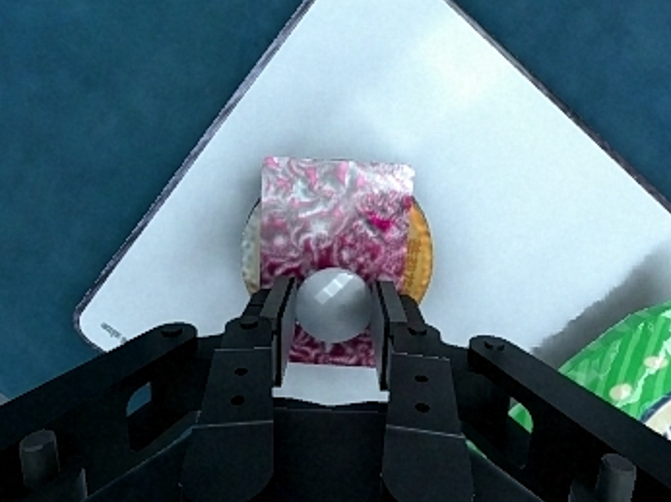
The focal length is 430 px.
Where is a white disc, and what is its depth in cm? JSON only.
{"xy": [328, 316], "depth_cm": 15.5}
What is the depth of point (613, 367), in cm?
17.2
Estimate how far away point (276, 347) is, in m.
0.123
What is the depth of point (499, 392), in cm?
10.5
